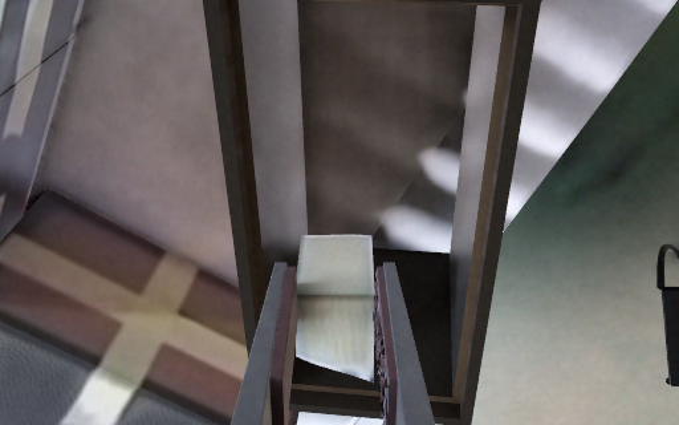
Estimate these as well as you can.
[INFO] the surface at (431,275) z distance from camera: 0.41m
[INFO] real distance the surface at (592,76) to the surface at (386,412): 0.27m
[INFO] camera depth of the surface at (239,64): 0.24m
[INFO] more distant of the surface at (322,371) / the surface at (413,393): the surface at (322,371)
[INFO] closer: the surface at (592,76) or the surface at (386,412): the surface at (386,412)
